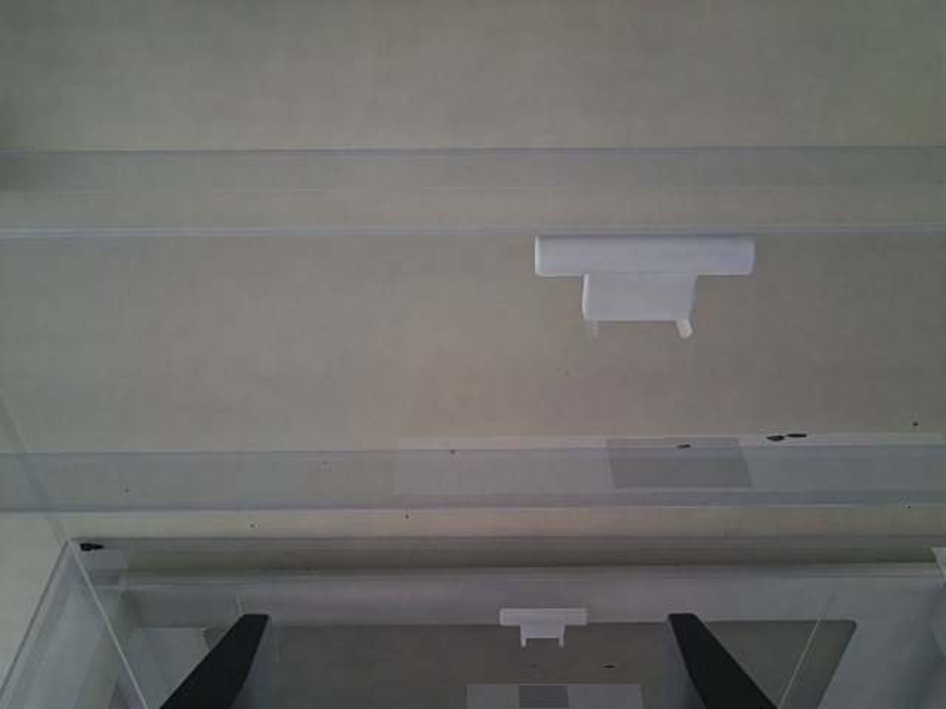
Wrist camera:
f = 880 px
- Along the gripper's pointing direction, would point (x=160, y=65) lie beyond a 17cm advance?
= no
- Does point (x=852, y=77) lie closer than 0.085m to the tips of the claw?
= no
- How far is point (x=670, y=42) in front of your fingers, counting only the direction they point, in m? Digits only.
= 0.121
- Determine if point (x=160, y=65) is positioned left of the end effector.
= yes
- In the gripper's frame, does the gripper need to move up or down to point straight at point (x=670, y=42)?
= up
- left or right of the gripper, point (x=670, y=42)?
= right
